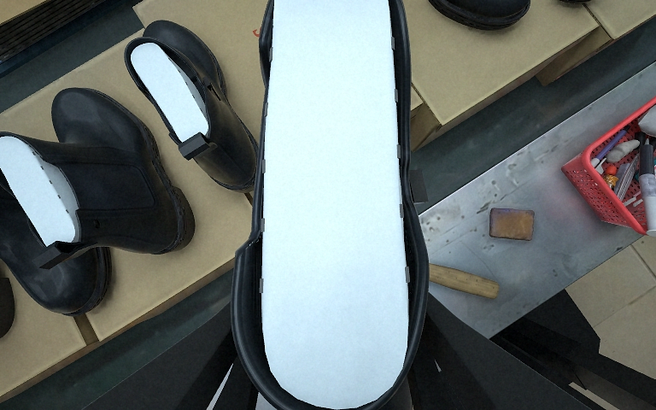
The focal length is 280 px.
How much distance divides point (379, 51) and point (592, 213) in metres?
0.588

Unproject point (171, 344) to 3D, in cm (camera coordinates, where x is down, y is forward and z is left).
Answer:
(23.6, 47.8, 26.5)

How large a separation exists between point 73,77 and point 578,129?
0.785 metres

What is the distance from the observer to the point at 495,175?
47.3 cm

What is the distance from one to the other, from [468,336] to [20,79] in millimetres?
815

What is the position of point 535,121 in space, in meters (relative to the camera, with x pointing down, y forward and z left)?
(-0.146, 0.494, -0.363)

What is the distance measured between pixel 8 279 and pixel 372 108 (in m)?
0.535

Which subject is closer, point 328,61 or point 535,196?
point 328,61

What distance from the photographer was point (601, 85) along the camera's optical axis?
0.496 metres

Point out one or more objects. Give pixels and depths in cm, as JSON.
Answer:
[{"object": "red plastic basket", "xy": [603, 213], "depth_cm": 44.8}, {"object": "marker", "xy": [647, 166], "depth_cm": 42.5}, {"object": "black boot", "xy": [178, 73], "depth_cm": 22.5}]

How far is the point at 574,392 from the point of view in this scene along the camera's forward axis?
20.52 inches

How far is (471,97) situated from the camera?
36.9 centimetres

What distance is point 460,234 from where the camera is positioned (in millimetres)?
467

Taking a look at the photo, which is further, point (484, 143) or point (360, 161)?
point (484, 143)

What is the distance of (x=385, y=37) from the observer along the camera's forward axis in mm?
64

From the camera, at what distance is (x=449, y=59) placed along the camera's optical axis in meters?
0.375

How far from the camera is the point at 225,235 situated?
14.47 inches

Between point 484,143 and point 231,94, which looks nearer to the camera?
point 231,94
